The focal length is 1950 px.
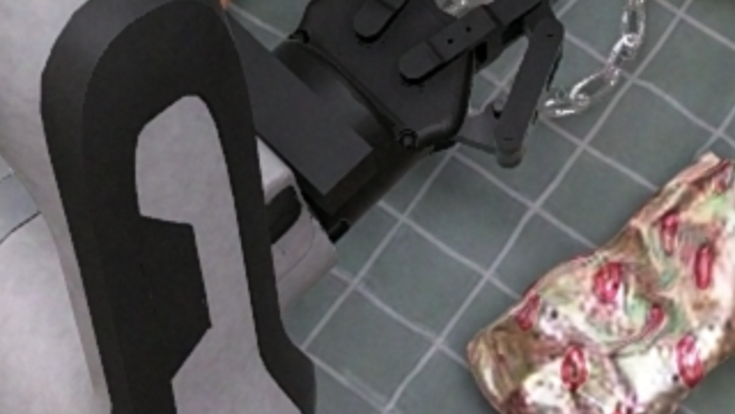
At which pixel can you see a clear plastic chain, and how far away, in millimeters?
(609,77), 907 millimeters

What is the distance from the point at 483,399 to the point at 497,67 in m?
0.158

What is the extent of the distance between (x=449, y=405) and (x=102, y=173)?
39.6 centimetres

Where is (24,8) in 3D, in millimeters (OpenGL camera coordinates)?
(-86, 50, -493)

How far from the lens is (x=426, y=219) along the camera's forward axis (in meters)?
0.910

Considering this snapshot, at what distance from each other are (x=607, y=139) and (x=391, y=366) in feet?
0.481

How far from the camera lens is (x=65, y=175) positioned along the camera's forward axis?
0.519 metres

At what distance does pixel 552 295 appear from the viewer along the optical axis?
860 millimetres

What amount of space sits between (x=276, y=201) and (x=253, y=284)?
127 mm

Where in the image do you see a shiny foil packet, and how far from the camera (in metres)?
(722, 244), 0.847 metres

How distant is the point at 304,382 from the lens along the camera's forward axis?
2.137 feet

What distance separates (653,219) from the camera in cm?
87.8

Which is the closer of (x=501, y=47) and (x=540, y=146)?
(x=501, y=47)

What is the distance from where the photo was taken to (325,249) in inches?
30.35

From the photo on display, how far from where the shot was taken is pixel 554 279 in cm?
86.4

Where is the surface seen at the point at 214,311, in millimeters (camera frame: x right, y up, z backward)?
(-46, -31, -582)

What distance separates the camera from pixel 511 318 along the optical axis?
857mm
